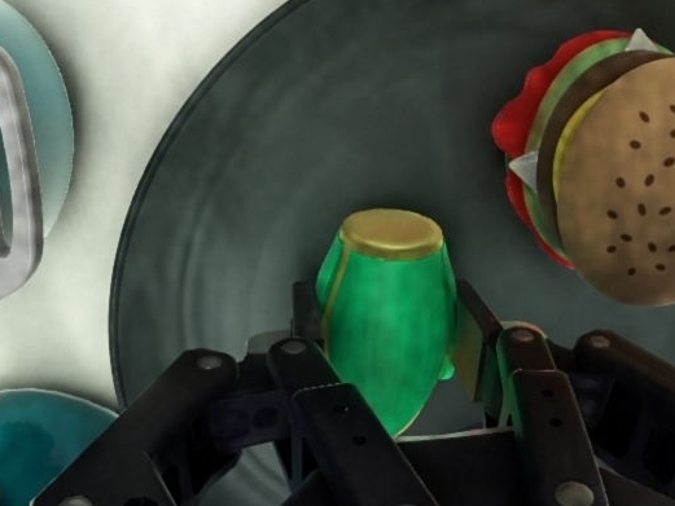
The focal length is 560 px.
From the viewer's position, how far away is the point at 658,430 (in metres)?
0.11

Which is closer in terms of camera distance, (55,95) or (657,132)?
(657,132)

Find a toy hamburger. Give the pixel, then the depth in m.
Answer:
(612, 167), 0.114 m

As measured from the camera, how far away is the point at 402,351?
0.467ft

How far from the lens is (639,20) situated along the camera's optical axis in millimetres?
152

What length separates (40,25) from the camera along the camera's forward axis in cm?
14.7

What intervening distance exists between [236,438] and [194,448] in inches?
0.45

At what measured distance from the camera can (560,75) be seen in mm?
142

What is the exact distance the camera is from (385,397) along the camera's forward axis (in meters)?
0.15

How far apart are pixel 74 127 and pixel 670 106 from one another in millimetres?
168

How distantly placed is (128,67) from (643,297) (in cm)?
16.0

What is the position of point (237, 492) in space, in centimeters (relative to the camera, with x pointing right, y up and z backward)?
(-3.6, -9.1, -19.5)

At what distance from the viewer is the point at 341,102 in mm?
161

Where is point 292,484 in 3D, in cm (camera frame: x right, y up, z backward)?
(-0.9, -4.9, -10.9)

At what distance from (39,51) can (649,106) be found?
0.16 meters

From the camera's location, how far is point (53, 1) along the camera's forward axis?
0.14 metres
